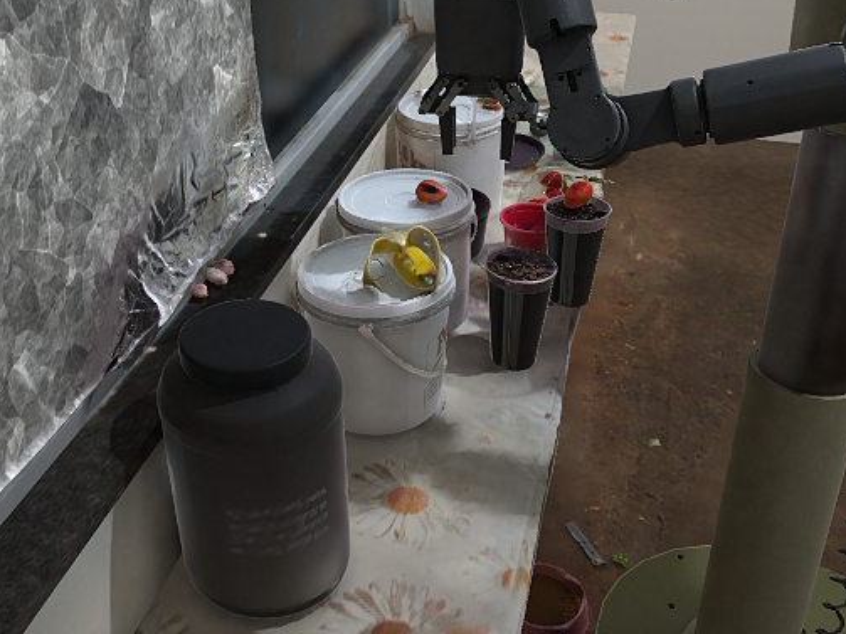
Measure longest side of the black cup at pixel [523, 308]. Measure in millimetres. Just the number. 160
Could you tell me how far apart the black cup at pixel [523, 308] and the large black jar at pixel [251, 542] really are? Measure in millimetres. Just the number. 507
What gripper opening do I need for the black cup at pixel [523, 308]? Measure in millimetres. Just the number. 70
